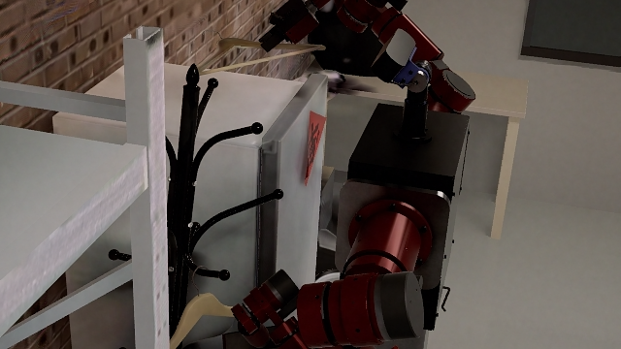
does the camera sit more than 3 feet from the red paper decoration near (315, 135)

Yes.

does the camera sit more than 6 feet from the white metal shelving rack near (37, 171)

No.

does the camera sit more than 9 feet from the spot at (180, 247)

No.

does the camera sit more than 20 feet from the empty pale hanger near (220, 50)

No.

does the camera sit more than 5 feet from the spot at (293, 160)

Yes.

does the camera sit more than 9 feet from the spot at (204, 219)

No.

